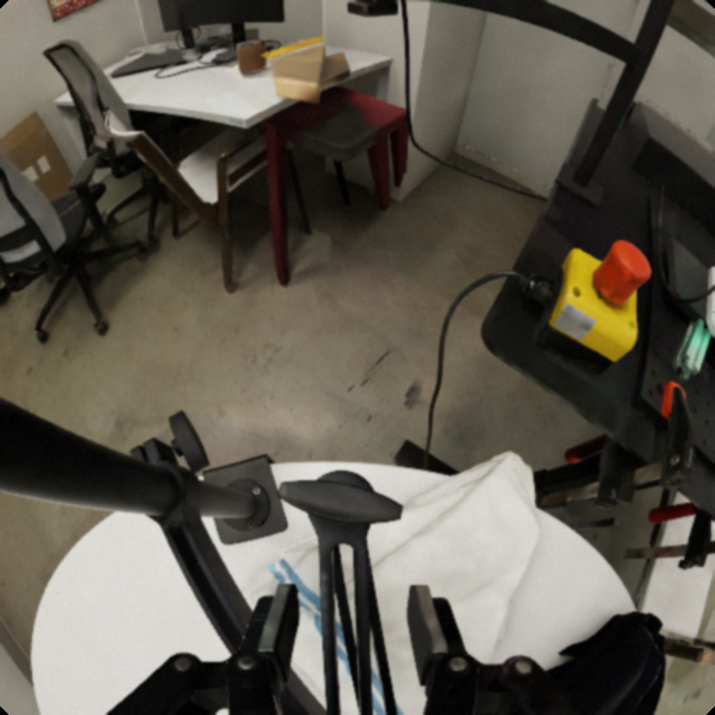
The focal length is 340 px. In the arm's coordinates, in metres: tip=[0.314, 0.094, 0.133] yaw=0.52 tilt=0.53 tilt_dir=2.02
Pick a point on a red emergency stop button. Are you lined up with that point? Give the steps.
Red emergency stop button: pixel (631, 266)
Going straight down, the gripper lands at: (346, 551)
Error right in the image ≈ 0.194 m
Error up in the image ≈ 0.176 m
Image right, in the arm's axes = (cos(yaw), sin(yaw)) = (cos(0.52), sin(0.52)) = (0.868, 0.497)
Image up, in the arm's axes = (-sin(yaw), cos(yaw)) = (-0.497, 0.868)
Move = error right × image right + error up × image up = 0.194 × (0.868, 0.497) + 0.176 × (-0.497, 0.868) = (0.081, 0.249) m
New position = tip + move = (0.314, 0.094) + (0.081, 0.249) = (0.395, 0.343) m
Distance to move = √(0.081² + 0.249²) = 0.262 m
Lined up (within 0.02 m)? 0.262 ≥ 0.02, so no
